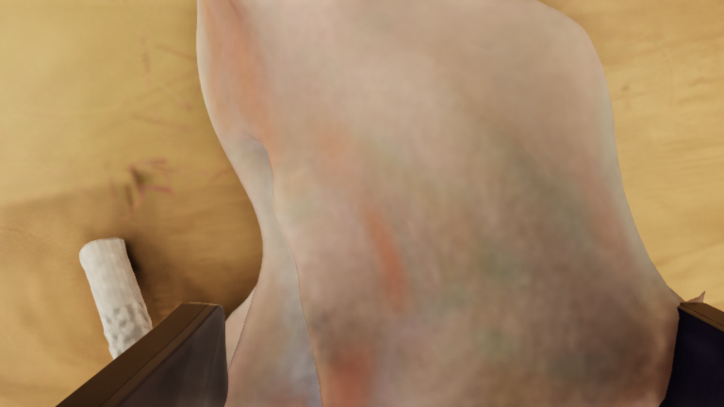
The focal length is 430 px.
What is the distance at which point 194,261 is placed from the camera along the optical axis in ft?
0.485

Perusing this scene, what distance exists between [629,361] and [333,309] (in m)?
0.054

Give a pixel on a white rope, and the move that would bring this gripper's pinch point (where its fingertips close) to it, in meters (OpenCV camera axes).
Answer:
(102, 271), offset (-0.097, -0.005, 0.035)

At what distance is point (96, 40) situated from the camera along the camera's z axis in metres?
0.137

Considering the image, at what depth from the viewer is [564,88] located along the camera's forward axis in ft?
0.276

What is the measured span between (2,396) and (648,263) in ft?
0.691

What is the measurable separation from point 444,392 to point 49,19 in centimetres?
15.8

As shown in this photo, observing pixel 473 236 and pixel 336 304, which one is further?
pixel 336 304

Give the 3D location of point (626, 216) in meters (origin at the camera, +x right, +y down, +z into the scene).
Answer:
(0.050, 0.002, 0.081)

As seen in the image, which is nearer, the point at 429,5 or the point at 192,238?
the point at 429,5

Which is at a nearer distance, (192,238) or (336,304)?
(336,304)

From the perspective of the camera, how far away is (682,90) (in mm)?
135

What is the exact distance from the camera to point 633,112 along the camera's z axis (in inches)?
5.37

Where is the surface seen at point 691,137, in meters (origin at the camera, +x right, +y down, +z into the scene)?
(0.106, -0.021, 0.137)

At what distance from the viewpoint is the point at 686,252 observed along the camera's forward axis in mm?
143

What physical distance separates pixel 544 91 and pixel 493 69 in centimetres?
1.1

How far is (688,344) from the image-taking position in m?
0.075

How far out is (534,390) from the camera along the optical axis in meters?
0.070
